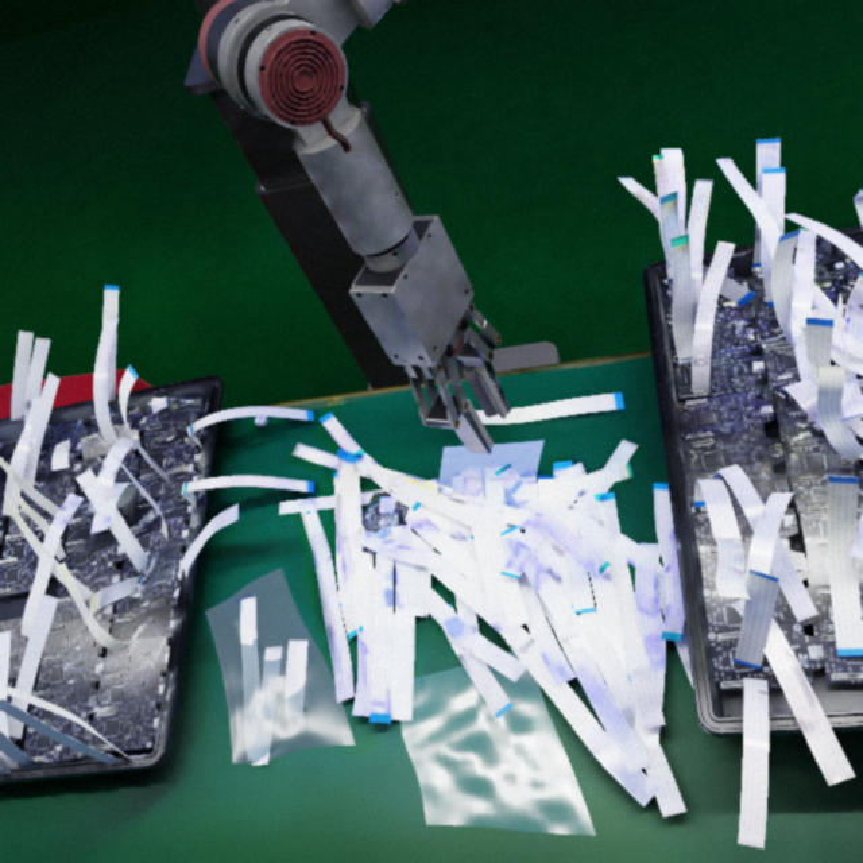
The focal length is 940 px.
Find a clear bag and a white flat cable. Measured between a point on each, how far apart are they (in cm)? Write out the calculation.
Clear bag: at (293, 669), depth ≈ 81.4 cm
White flat cable: at (433, 503), depth ≈ 86.1 cm
Offset across the image ≈ 18.6 cm
Depth offset = 86.1 - 81.4 = 4.7 cm
Distance = √(offset across the image² + depth offset²) = √(18.6² + 4.7²) = 19.2 cm
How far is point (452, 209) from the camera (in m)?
2.37
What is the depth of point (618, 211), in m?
2.20
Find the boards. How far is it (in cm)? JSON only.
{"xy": [762, 575], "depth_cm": 54.4}
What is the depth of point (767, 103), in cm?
224.7
